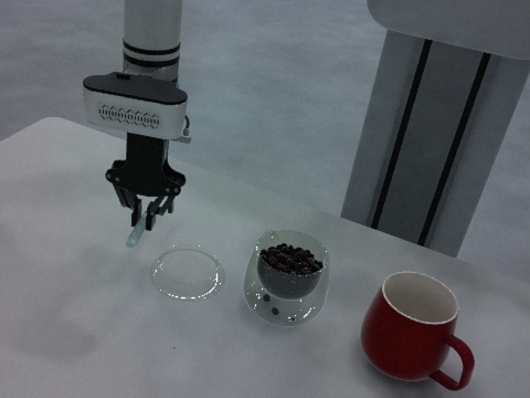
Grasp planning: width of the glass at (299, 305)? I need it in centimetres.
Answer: 9.2 centimeters
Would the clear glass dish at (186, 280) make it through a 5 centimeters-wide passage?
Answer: nope
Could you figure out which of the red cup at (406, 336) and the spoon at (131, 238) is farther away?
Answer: the spoon
